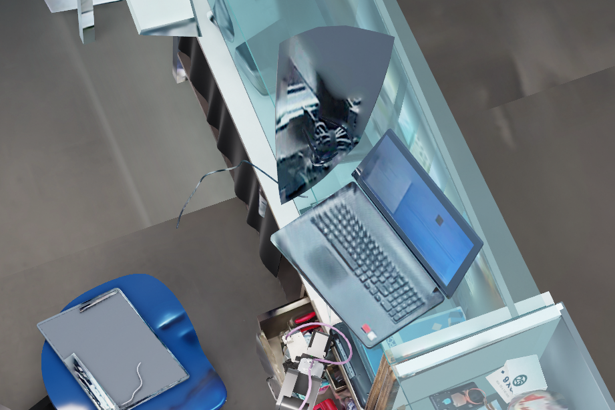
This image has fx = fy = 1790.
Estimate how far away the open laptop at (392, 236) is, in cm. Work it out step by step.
True size ≈ 41.0 cm
Endpoints: (322, 299), (443, 192)
Size in pixels = sqrt((443 - 322)^2 + (299 - 192)^2) = 162 px
Depth = focal length * true size / size in pixels = 1790 * 41.0 / 162 = 453.0 cm
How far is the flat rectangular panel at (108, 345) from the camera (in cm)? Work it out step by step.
True size ≈ 34.2 cm
Endpoints: (78, 304), (148, 399)
Size in pixels = sqrt((148 - 78)^2 + (399 - 304)^2) = 118 px
Depth = focal length * true size / size in pixels = 1790 * 34.2 / 118 = 518.8 cm
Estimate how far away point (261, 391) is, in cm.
542.7
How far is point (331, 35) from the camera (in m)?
4.628
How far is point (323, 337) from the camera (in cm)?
478.8
